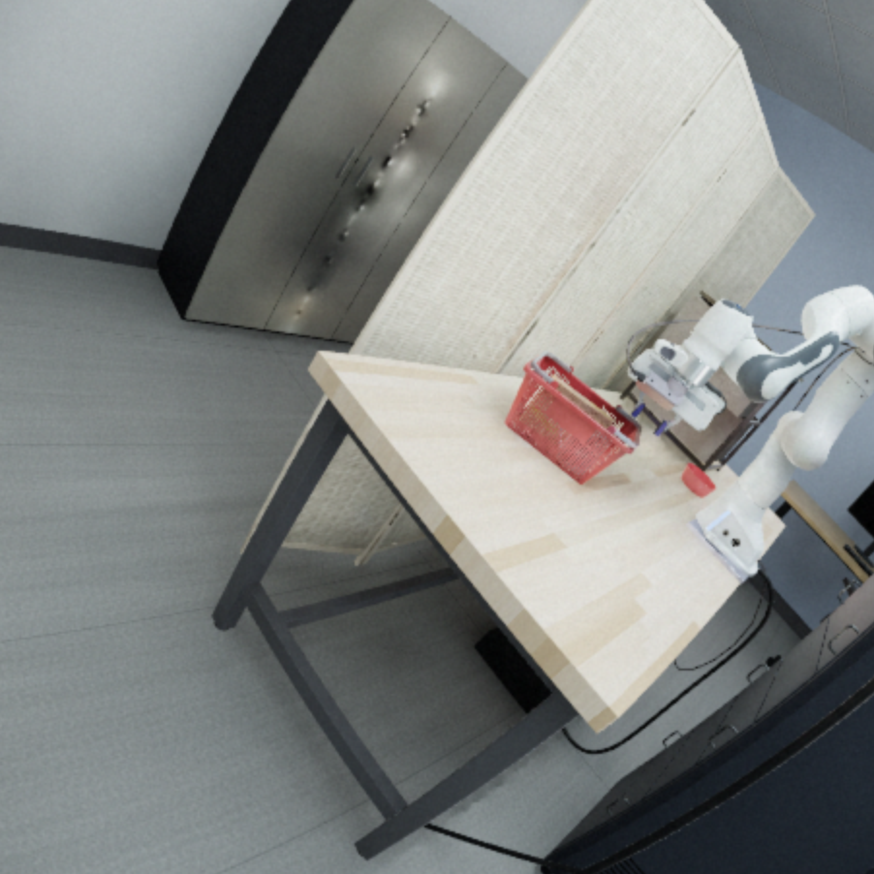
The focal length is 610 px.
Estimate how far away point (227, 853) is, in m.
0.942
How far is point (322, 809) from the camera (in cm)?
114.7
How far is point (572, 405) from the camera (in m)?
1.178
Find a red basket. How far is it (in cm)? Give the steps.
Location: (630, 431)
Edges: (521, 382), (618, 459)
Size in the image = sqrt((618 - 521)**2 + (459 - 382)**2) = 124 px
True size ~ 24.6 cm
Distance from the camera = focal length * true size / size in the image = 610 * 24.6 / 124 = 121.0 cm
